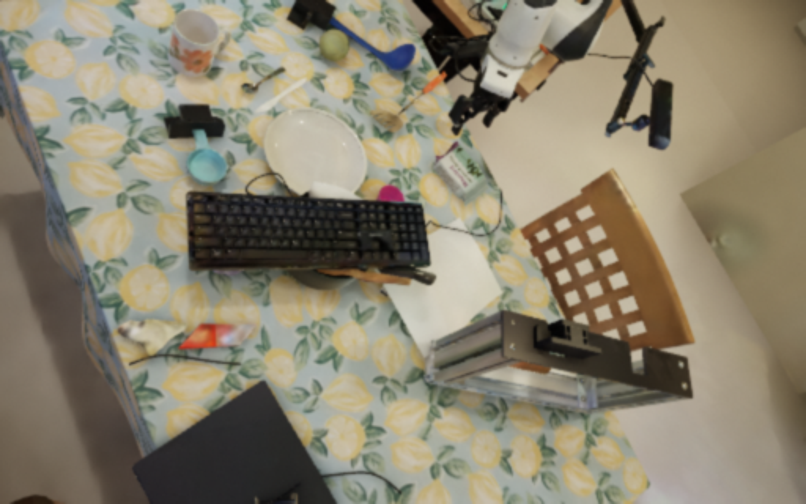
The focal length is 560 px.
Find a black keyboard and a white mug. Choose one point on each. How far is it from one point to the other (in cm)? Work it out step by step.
Black keyboard: at (369, 240), depth ≈ 104.7 cm
White mug: at (191, 29), depth ≈ 110.3 cm
Offset across the image ≈ 54.2 cm
Depth offset = 110.3 - 104.7 = 5.6 cm
Distance = sqrt(offset across the image^2 + depth offset^2) = sqrt(54.2^2 + 5.6^2) = 54.5 cm
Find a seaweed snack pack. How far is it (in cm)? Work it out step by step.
Position in the image: (463, 180)
Edges: (445, 154), (478, 195)
Size in the image = sqrt((478 - 445)^2 + (195 - 154)^2) = 53 px
True size ≈ 12.4 cm
Distance = focal length * true size / size in the image = 560 * 12.4 / 53 = 131.0 cm
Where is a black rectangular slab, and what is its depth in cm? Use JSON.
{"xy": [257, 449], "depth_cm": 90.6}
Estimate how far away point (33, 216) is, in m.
1.594
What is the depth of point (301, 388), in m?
0.993
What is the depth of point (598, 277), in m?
1.363
